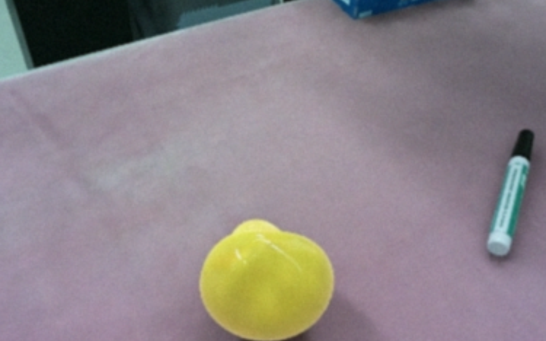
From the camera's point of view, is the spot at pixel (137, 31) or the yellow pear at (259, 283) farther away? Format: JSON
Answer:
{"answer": "spot at pixel (137, 31)"}
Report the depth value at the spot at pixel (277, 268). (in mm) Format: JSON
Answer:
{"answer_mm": 261}
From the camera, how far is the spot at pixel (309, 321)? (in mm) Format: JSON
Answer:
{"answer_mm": 270}
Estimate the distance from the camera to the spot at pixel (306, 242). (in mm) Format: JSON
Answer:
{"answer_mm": 275}
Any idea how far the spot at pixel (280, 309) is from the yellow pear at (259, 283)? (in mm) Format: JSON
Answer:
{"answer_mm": 17}
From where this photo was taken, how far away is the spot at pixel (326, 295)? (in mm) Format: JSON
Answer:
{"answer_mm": 273}
